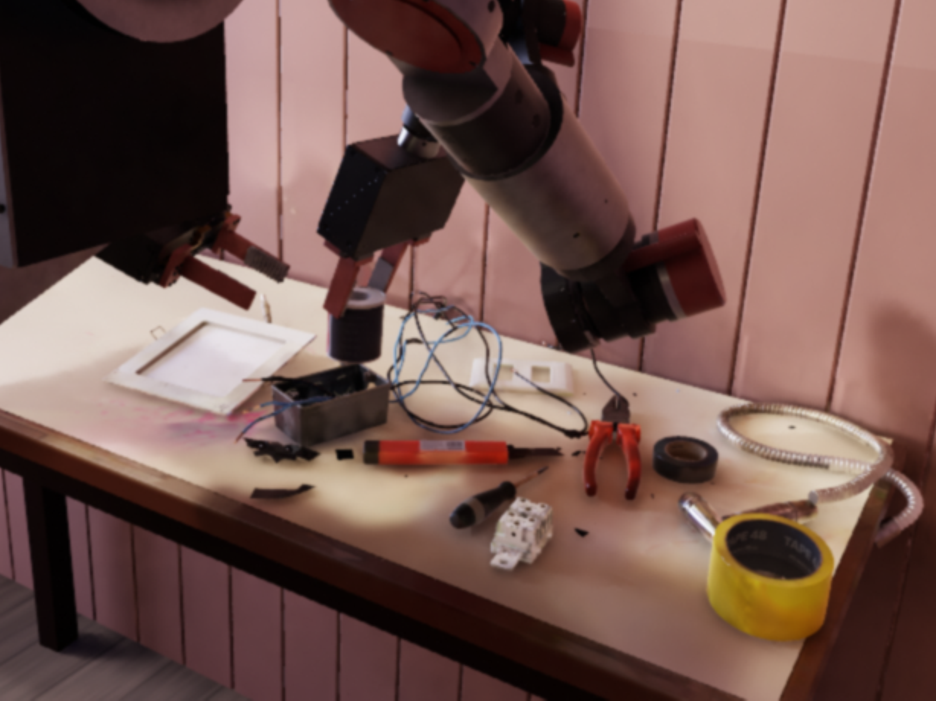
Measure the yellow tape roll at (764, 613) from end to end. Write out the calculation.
Actual span ≈ 9.5 cm
Edge pixels: (709, 567), (830, 587)
Apparent span = √((830 − 709)² + (587 − 567)²) = 123 px
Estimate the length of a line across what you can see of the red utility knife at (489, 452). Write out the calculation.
Actual span ≈ 19.7 cm
Edge pixels: (362, 452), (559, 452)
Apparent span = 559 − 362 = 197 px
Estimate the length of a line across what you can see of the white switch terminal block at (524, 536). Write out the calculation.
Actual span ≈ 4.6 cm
Edge pixels: (495, 528), (545, 543)
Apparent span = √((545 − 495)² + (543 − 528)²) = 52 px
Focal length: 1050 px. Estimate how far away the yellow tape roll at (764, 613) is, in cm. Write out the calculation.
Depth = focal length × actual span ÷ apparent span = 1050 × 9.5 ÷ 123 = 81.1 cm
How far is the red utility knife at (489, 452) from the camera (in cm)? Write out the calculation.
Depth = focal length × actual span ÷ apparent span = 1050 × 19.7 ÷ 197 = 105.0 cm
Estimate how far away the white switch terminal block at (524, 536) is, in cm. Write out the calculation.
Depth = focal length × actual span ÷ apparent span = 1050 × 4.6 ÷ 52 = 92.9 cm
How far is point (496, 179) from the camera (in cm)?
52.2
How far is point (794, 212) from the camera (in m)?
1.143
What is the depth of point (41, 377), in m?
1.168
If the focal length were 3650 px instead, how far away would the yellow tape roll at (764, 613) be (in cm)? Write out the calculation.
Depth = focal length × actual span ÷ apparent span = 3650 × 9.5 ÷ 123 = 281.9 cm
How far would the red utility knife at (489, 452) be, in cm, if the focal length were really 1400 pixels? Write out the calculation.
Depth = focal length × actual span ÷ apparent span = 1400 × 19.7 ÷ 197 = 140.0 cm
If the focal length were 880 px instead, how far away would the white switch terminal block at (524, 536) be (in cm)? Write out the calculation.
Depth = focal length × actual span ÷ apparent span = 880 × 4.6 ÷ 52 = 77.8 cm
